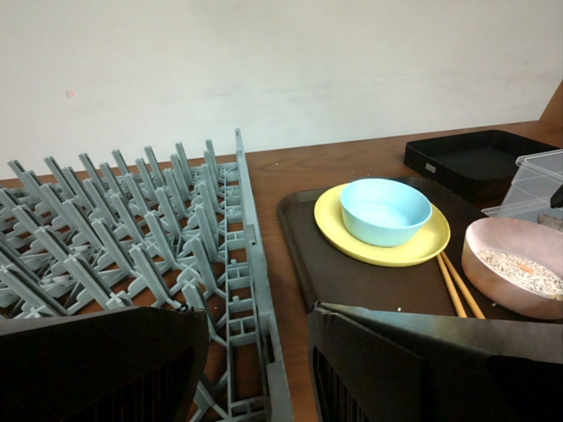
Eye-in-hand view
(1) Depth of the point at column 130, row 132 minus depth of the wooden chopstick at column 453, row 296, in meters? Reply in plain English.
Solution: Around 0.283 m, I think.
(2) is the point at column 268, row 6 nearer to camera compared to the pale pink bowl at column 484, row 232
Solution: nope
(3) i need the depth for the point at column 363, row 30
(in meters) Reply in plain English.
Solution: Somewhere near 0.511 m.
